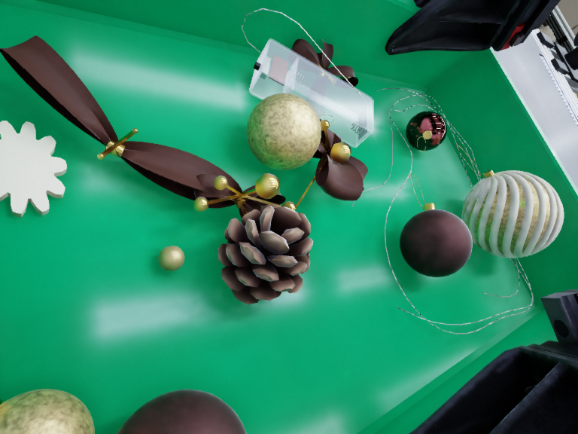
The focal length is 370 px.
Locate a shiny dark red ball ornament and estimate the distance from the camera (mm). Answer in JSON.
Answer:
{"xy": [427, 124], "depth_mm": 270}

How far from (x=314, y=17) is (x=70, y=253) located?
0.617 ft

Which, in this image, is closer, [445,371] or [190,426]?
[190,426]

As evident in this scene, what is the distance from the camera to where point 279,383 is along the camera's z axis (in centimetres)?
14.9

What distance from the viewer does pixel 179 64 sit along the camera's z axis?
19.2 centimetres

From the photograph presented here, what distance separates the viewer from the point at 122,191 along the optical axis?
14.7cm

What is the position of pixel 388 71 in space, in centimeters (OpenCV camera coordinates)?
(8.2, -12.0, 30.4)

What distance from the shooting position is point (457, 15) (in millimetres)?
257

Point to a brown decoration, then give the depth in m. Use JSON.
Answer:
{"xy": [283, 242], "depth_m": 0.129}

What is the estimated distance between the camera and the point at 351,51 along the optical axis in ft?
0.866

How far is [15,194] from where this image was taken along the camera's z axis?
0.123m

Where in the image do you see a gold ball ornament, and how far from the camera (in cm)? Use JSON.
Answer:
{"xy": [276, 125], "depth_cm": 16.8}

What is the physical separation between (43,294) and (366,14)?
23.4 cm

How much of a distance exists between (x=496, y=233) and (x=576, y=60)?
3.711 ft

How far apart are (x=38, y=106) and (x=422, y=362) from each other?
0.710 ft

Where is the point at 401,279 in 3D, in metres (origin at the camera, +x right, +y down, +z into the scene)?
(0.067, 0.037, 0.218)

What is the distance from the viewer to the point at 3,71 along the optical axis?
0.462 ft

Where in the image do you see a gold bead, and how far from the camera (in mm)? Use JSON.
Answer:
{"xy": [171, 261], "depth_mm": 137}

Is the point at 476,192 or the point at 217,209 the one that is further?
the point at 476,192

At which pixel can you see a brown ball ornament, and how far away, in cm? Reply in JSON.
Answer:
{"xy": [422, 249], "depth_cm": 20.3}

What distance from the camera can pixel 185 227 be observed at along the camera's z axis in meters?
0.155

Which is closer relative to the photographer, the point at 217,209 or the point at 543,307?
the point at 217,209
